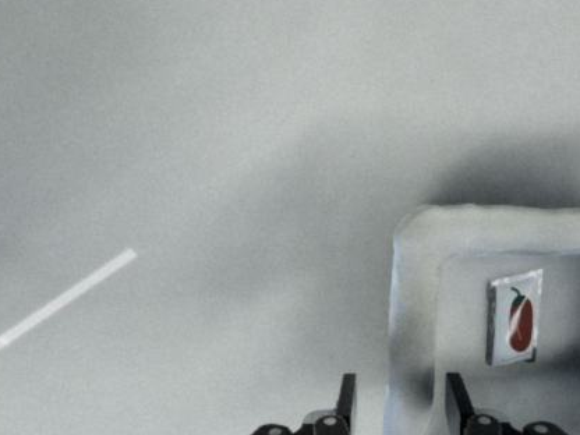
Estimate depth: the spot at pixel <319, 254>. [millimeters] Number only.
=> 276
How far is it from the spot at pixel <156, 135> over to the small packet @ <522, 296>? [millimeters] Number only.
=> 231
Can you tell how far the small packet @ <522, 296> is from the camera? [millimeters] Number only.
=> 256
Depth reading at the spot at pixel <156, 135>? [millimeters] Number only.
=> 272
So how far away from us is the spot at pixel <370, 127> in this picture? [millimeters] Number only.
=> 264
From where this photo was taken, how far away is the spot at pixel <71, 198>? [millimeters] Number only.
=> 280
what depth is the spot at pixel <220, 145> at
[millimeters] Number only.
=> 271
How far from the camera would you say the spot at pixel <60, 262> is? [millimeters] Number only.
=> 285
